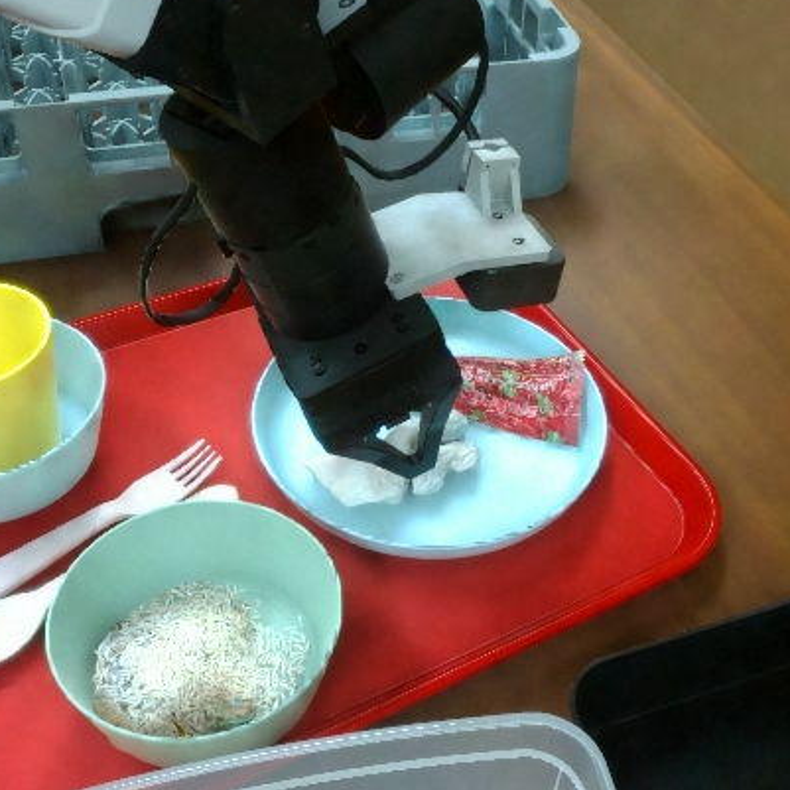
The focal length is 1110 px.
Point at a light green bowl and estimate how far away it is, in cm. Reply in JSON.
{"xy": [180, 550], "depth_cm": 50.7}
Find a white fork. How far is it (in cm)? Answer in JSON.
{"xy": [52, 546], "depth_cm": 52.5}
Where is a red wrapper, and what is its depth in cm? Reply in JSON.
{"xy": [507, 387], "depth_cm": 60.8}
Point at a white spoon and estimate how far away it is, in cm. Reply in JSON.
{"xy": [8, 629], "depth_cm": 49.6}
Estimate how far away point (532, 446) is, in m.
0.595
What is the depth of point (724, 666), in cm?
49.2
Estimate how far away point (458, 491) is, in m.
0.569
